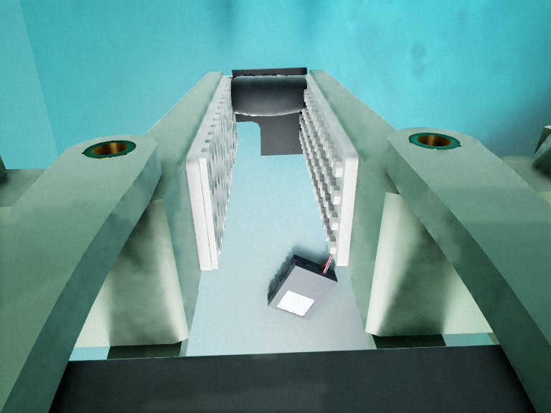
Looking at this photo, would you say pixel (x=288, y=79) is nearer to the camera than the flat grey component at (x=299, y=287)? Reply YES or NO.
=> YES.
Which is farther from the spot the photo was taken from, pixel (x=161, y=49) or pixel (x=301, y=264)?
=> pixel (x=301, y=264)
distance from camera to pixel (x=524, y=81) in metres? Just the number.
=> 0.154
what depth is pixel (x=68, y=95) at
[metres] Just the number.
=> 0.151
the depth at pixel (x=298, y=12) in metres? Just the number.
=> 0.139
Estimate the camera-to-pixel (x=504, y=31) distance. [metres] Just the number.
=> 0.144
